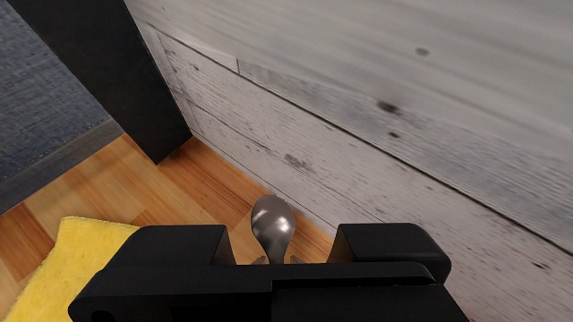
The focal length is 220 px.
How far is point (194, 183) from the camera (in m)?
0.208
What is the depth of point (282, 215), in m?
0.158
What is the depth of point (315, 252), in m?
0.179
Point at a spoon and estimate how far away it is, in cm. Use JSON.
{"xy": [277, 236], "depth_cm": 14.9}
